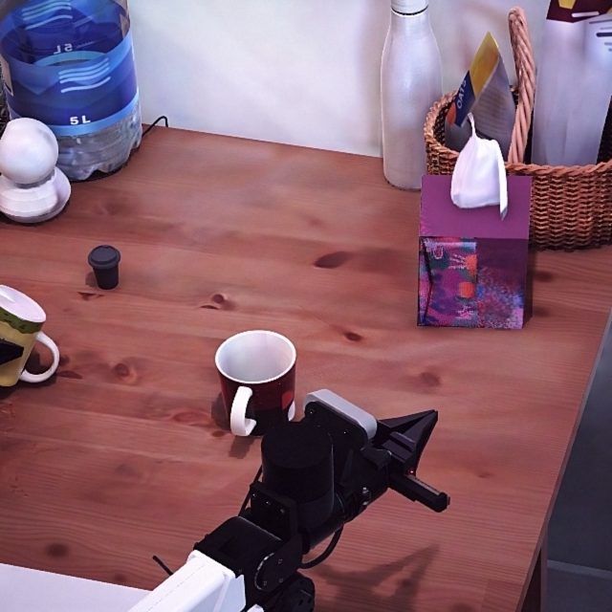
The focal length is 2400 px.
- the dark red coffee cup located at (251,406) distance from lens (metres): 2.42
- depth at the surface at (513,328) (metres): 2.56
- the yellow-green coffee cup located at (17,306) camera distance (metres): 2.50
- the surface at (494,153) depth estimate (metres): 2.49
- depth at the colourful tissue box located at (459,254) (metres): 2.50
- the small black container located at (105,274) distance from viewpoint (metres): 2.63
